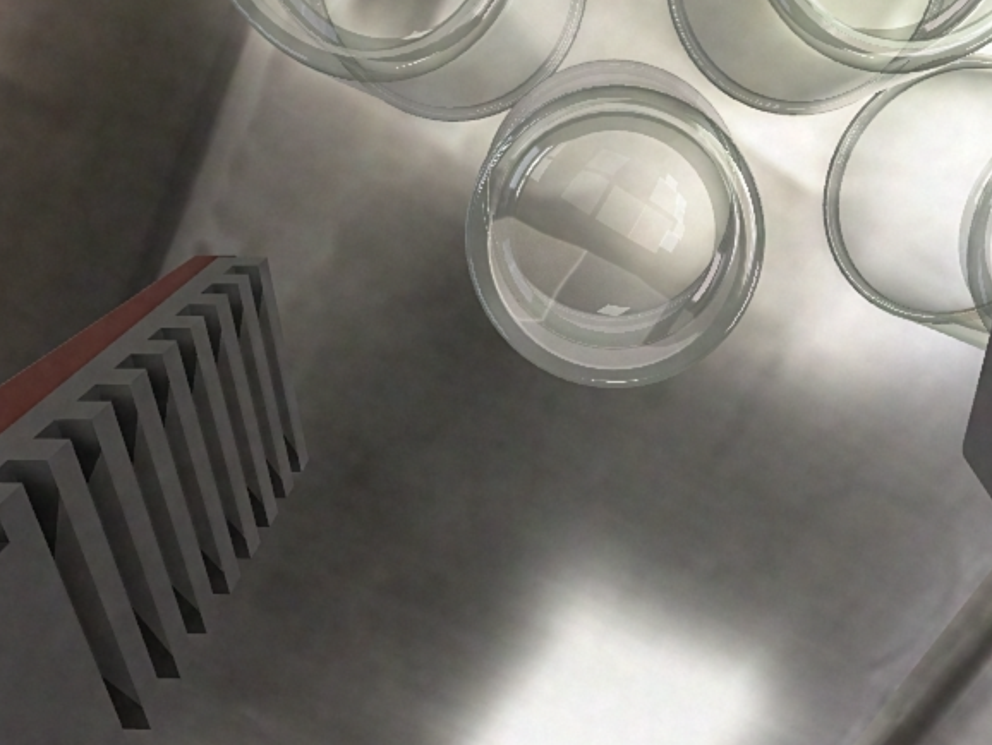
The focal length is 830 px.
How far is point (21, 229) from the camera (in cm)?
17.0
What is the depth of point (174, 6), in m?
0.156
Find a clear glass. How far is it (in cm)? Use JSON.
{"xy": [580, 201], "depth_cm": 10.9}
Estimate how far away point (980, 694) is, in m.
0.196
